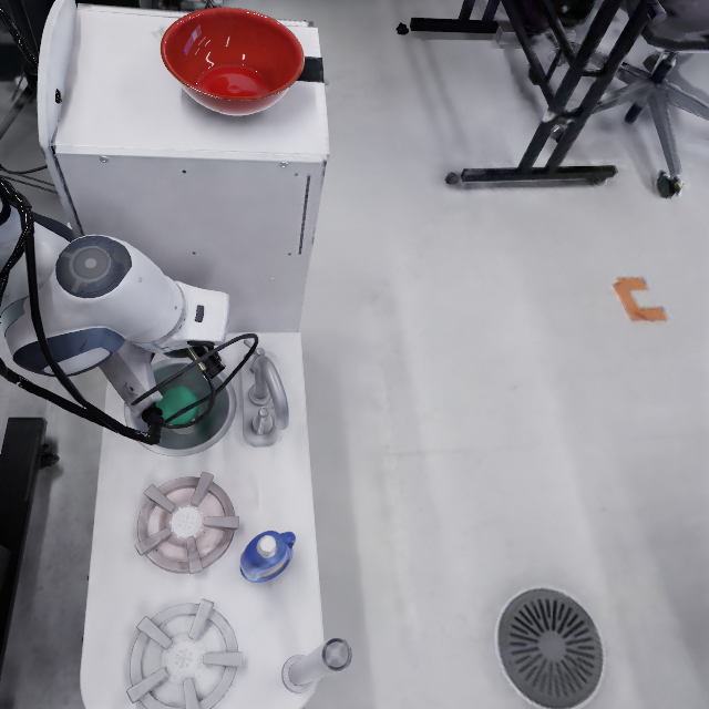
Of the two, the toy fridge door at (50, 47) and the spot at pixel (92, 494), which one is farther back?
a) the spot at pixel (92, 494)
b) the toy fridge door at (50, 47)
a
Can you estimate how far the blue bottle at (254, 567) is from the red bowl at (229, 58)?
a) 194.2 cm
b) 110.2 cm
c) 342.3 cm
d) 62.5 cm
d
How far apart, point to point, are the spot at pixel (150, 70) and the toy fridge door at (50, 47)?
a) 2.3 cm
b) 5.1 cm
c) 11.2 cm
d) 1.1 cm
c
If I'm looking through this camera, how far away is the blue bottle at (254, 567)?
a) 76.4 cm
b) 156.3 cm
a
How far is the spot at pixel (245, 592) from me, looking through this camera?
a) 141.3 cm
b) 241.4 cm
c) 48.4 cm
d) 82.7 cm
d
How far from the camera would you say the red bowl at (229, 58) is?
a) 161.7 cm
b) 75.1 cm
b
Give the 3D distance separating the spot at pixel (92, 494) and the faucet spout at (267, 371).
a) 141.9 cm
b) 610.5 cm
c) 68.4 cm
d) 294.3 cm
c
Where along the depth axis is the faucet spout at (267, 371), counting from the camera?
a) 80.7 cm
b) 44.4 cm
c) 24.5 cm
a
